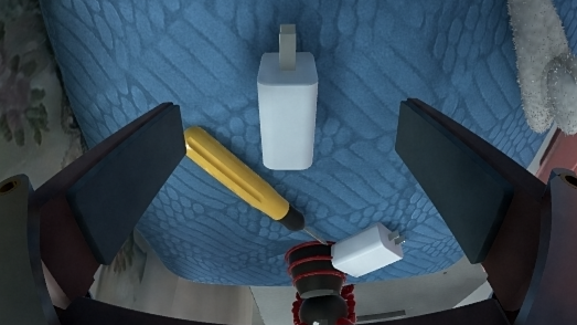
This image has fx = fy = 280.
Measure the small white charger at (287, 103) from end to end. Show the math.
Real size ≈ 6.5 cm
Endpoints: (287, 24), (287, 170)
Size in pixels = 170 − 24 = 146 px
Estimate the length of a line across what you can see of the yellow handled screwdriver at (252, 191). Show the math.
Real size ≈ 1.9 cm
Endpoints: (245, 201), (262, 179)
Size in pixels = √((262 − 245)² + (201 − 179)²) = 28 px
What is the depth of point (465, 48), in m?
0.124
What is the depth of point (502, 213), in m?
0.041
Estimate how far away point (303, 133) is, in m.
0.118
